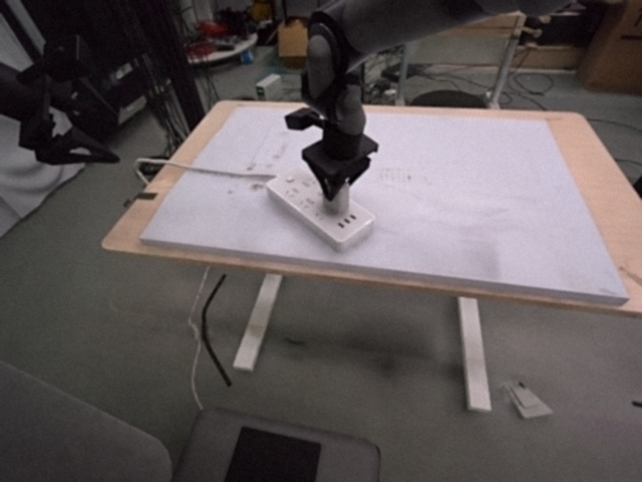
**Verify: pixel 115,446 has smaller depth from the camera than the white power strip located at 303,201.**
yes

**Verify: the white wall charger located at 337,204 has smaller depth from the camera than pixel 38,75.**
no

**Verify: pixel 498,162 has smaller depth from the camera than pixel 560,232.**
no

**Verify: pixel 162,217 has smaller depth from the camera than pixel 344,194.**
no

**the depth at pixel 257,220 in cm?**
60.6 cm

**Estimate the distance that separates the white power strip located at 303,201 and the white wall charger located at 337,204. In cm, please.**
7.6 cm

